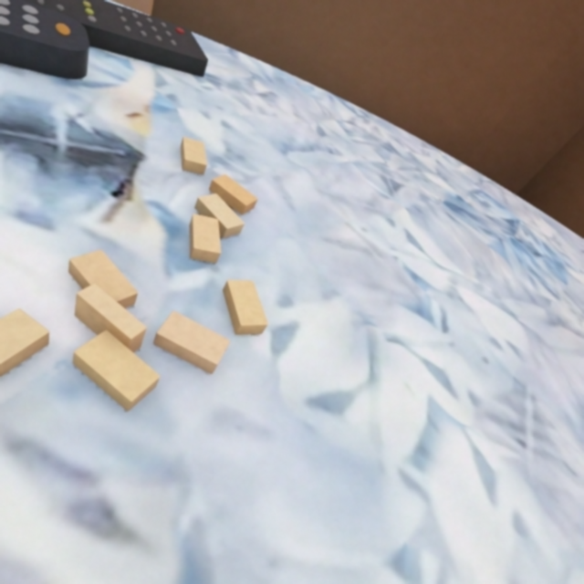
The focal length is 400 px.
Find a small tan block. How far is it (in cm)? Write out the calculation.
Position in the image: (103, 368)
Endpoints: (85, 343), (145, 395)
Size in the image = √((145 − 85)² + (395 − 343)²) = 79 px
True size ≈ 2.1 cm
Depth = focal length × true size ÷ size in the image = 400 × 2.1 ÷ 79 = 10.6 cm
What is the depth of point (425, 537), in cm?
11.4
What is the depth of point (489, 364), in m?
0.185
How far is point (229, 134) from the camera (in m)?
0.225
